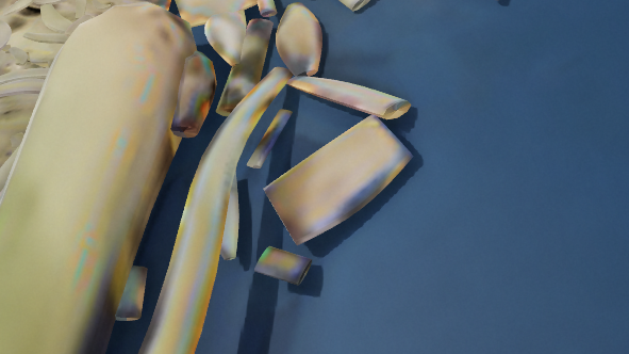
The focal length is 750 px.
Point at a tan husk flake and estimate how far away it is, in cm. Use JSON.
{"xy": [374, 163], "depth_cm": 14.5}
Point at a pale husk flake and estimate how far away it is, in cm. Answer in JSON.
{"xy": [292, 26], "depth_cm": 18.7}
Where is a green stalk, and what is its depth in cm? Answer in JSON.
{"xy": [53, 303], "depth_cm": 14.2}
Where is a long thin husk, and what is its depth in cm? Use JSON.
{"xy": [185, 309], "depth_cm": 13.2}
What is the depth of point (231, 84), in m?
0.185
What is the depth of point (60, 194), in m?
0.156
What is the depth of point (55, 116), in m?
0.169
